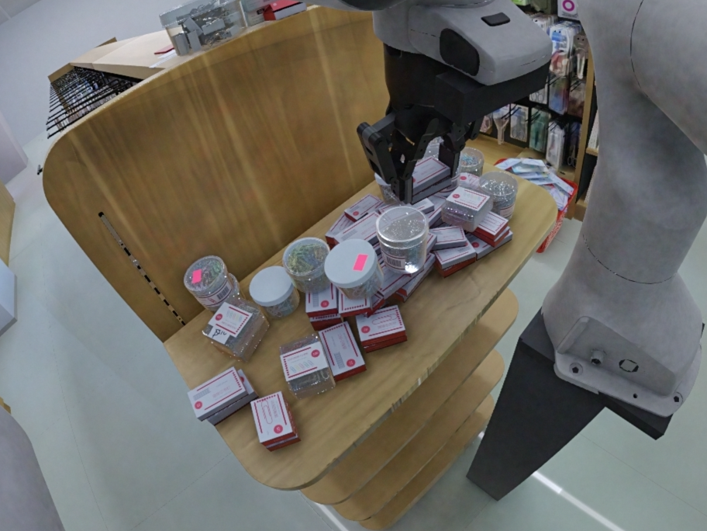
The paper clip carton at pixel (264, 415) is it farther from camera than the surface at (684, 268)? Return a boolean.

False

Is the surface at (661, 354) more distant from the camera than 0.2 m? Return a boolean.

True

I'm wondering how far the paper clip carton at pixel (264, 415) is from the surface at (314, 525). Use m.

1.000 m.

What's the distance to the surface at (326, 272) from the camera position (m)?

0.439 m.

What's the distance to the surface at (153, 106) from the camera position (m)?

0.379 m.

For this image, determine the depth of the surface at (128, 390). Use m.

1.619 m.

In this image, which is closer: the surface at (314, 525) or the surface at (215, 472)?

The surface at (314, 525).

